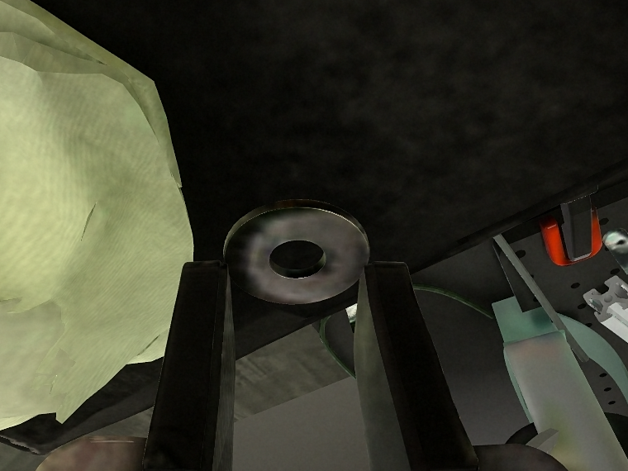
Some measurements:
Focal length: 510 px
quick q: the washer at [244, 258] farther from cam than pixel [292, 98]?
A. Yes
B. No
B.
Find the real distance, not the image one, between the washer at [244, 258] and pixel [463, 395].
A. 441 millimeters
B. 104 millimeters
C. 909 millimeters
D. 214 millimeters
A.
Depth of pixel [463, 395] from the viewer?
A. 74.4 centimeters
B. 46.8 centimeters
B.
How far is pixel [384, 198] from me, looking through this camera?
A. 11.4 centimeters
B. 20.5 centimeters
B.
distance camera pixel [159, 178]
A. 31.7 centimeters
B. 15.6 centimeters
B.
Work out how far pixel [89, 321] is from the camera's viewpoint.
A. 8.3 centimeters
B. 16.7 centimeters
B.
